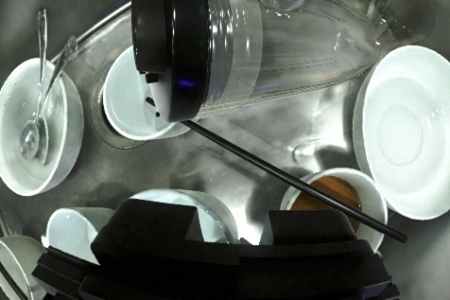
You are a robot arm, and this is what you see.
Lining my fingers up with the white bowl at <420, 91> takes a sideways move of 20.8 cm right.
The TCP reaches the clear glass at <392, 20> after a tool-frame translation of 14.2 cm right, 16.5 cm up and 7.8 cm forward.
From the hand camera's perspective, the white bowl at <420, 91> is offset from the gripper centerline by 9.9 cm up.
